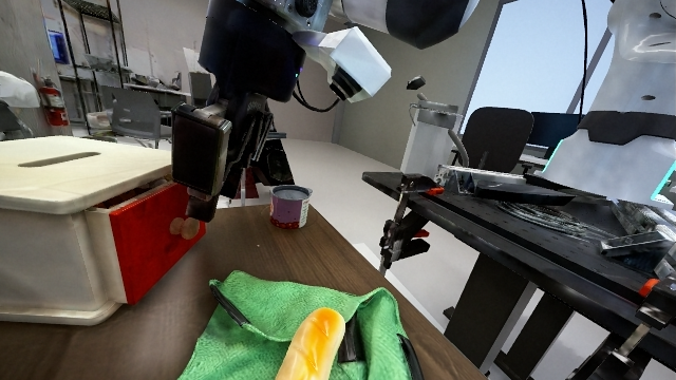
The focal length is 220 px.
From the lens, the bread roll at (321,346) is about 15 cm away.
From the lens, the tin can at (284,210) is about 34 cm away.
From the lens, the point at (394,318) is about 21 cm away.
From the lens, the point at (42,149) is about 21 cm away.
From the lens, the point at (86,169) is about 18 cm away.
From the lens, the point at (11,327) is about 16 cm away.
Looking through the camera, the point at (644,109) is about 34 cm away.
